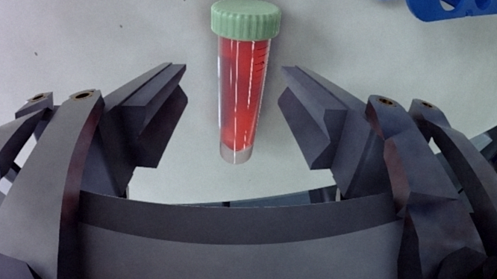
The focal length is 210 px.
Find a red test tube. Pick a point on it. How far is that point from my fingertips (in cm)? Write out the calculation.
Where the fingertips would meet: at (233, 82), depth: about 10.9 cm
Red test tube: at (238, 132), depth: about 13.7 cm
Ahead = object depth - fingertip depth = 13.7 - 10.9 = 2.8 cm
Right of the fingertips: about 0.3 cm
Down from the fingertips: about 2.8 cm
Total distance = sqrt(ahead^2 + right^2 + down^2) = sqrt(2.8^2 + 0.3^2 + 2.8^2) = 4.0 cm
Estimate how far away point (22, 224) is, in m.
0.011
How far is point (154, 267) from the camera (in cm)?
1.5
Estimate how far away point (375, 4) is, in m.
0.099
